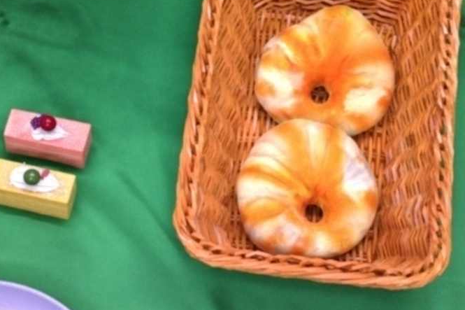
The camera sees the reddish pink cake located at 60,145 at a depth of 1.26 m.
The scene depth at the yellow cake located at 43,182 is 1.24 m.
The span of the reddish pink cake located at 60,145 along its longest direction is 0.07 m.
